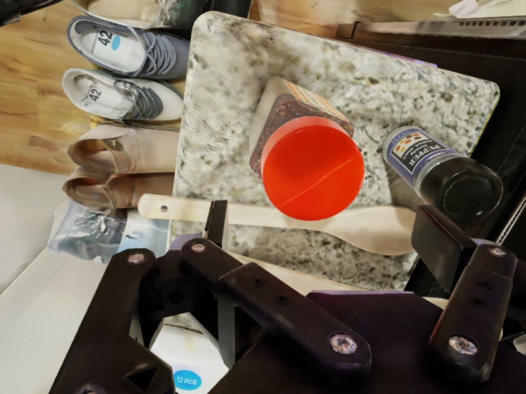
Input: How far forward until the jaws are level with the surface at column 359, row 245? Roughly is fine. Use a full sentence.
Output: Ignoring sideways offset, the surface at column 359, row 245 is ahead of the fingertips along the tool axis by 6 in.
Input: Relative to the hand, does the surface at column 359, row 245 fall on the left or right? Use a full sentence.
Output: To line up with the surface at column 359, row 245, the gripper must shift right.
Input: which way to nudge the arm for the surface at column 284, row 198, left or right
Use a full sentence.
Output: Measured against the claw, the surface at column 284, row 198 lies left.
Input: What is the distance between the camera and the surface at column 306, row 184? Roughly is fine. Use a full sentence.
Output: The surface at column 306, row 184 appears at a camera distance of 7 in.
